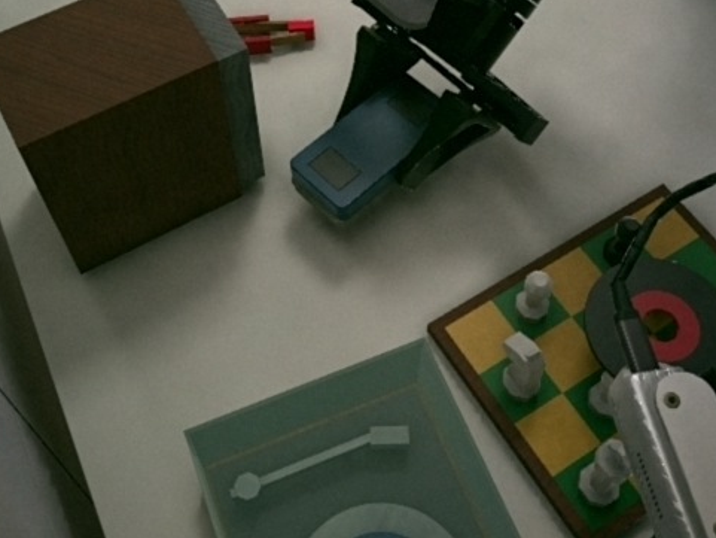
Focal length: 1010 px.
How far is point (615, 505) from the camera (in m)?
0.57
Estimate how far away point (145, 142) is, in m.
0.60
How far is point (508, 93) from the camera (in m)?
0.64
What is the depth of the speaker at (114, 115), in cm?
56.1
